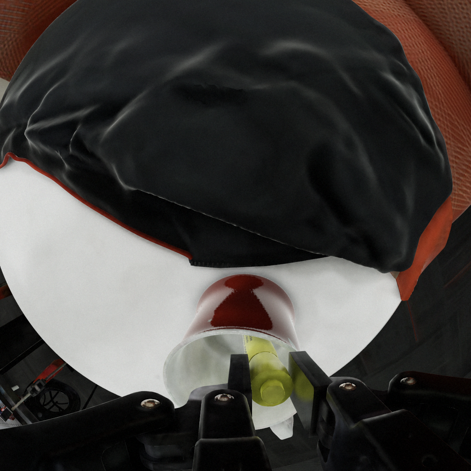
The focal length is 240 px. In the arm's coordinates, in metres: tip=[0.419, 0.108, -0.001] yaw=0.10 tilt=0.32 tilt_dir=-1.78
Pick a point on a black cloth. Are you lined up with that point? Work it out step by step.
Black cloth: at (255, 158)
Going straight down, the gripper lands at: (266, 342)
Gap right in the image ≈ -0.008 m
Gap up in the image ≈ 0.099 m
Image right, in the arm's axes = (cos(yaw), sin(yaw)) = (cos(0.10), sin(0.10)) = (0.995, 0.100)
Image up, in the arm's axes = (-sin(yaw), cos(yaw)) = (-0.100, 0.995)
Move = gap right × image right + gap up × image up = -0.008 × (0.995, 0.100) + 0.099 × (-0.100, 0.995) = (-0.018, 0.098) m
New position = tip + move = (0.419, 0.108) + (-0.018, 0.098) = (0.401, 0.206) m
Distance to move = √((-0.018)² + 0.098²) = 0.100 m
Lined up (within 0.02 m)? 0.100 ≥ 0.02, so no
